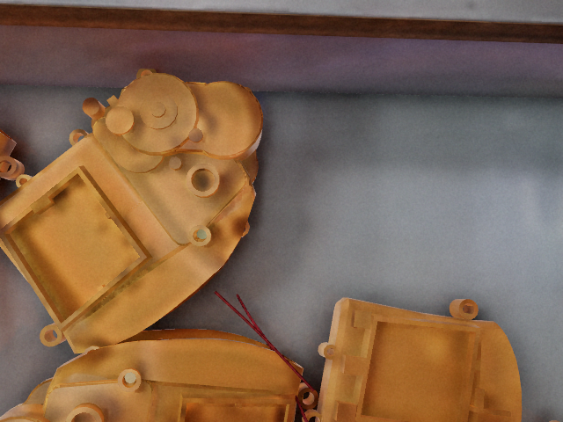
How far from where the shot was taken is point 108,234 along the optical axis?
18.8 centimetres

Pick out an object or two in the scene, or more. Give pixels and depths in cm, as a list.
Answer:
- orange gearbox (87, 208): 18.8 cm

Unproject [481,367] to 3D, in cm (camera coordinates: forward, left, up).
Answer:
(19.5, -7.2, -5.6)

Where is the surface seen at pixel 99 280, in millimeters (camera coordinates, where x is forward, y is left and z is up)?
(187, 63, -24)

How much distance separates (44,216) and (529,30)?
171 mm

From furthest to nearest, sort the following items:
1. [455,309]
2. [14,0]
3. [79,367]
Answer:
[455,309]
[79,367]
[14,0]

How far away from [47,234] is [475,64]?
0.164m

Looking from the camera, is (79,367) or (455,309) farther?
(455,309)

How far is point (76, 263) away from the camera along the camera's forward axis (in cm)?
18.7

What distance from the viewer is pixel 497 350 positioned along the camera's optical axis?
19.7 centimetres

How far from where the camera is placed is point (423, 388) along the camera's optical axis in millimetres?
194

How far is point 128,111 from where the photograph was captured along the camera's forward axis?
181mm

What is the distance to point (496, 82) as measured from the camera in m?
0.215

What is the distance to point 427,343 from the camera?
0.197 meters

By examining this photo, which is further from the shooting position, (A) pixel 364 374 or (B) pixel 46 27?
(A) pixel 364 374

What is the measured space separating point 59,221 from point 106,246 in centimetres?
1.9

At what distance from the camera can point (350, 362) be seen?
0.614ft

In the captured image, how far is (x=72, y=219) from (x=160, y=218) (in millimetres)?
31
